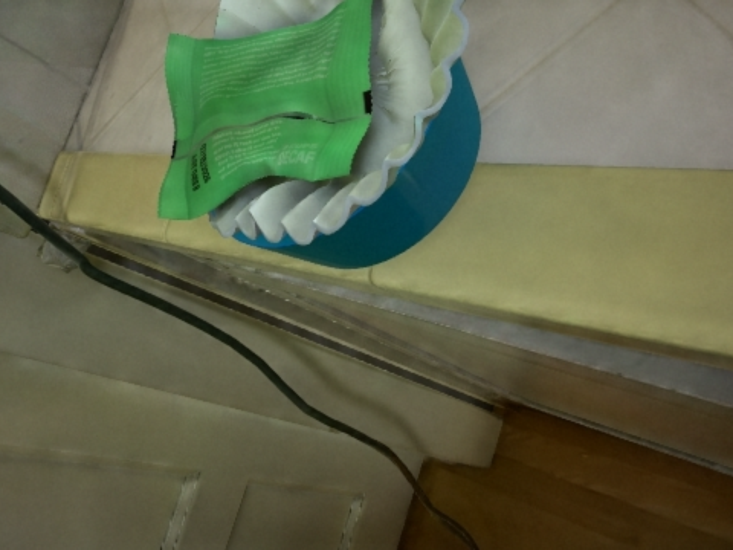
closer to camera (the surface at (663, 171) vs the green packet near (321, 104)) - The surface at (663, 171)
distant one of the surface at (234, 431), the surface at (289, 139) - The surface at (234, 431)
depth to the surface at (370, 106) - 0.231 meters
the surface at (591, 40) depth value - 0.243 meters
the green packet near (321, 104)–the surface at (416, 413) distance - 0.754 meters
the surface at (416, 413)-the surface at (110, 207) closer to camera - The surface at (110, 207)
